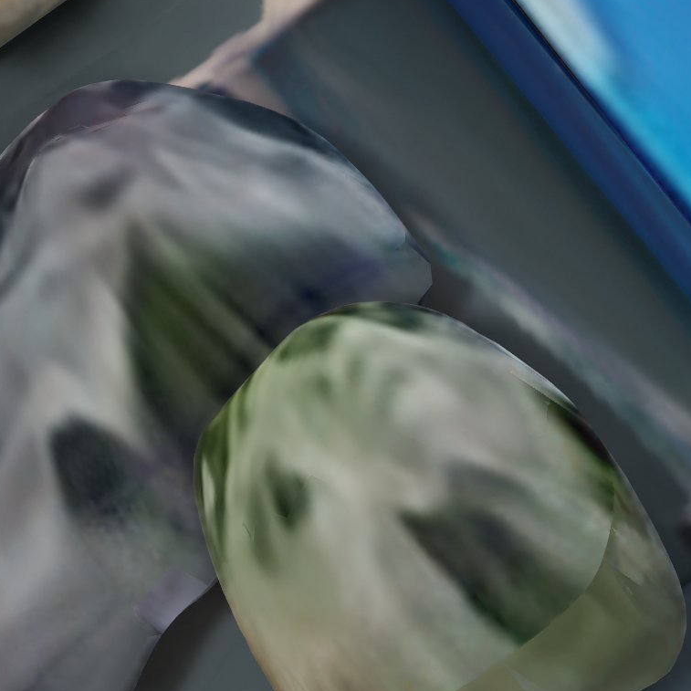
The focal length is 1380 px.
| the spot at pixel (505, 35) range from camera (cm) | 69.7 |
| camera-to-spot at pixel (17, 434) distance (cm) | 72.7 |
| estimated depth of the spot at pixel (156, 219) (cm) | 72.3 |
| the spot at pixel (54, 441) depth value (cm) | 71.8 |
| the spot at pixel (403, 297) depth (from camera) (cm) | 71.2 |
